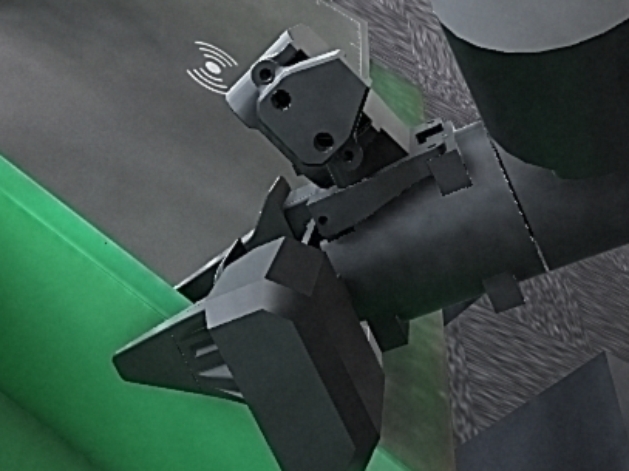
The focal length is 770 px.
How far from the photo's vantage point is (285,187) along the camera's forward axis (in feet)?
1.104

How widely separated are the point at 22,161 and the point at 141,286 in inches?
6.12

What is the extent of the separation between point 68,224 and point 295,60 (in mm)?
117

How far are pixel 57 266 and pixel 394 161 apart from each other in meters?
0.140

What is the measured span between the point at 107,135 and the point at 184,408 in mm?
205

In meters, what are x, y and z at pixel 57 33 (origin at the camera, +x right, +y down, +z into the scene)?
(-0.170, -0.134, 0.493)

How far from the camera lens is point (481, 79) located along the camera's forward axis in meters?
0.196

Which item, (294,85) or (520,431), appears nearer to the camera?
(294,85)

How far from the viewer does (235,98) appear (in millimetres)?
253

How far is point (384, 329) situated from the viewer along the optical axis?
10.69 inches

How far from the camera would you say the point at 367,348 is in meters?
0.234

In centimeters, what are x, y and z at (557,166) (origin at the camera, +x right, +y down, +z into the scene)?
(6.7, -2.0, 21.8)

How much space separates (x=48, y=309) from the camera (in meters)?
0.316

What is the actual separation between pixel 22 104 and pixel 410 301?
0.925ft

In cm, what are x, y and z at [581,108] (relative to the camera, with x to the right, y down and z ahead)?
(6.5, -3.1, 19.2)

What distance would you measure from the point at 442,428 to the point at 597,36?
1.293ft

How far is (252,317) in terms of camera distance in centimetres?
19.9

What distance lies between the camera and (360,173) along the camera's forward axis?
0.252m

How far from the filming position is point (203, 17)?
60.9 cm
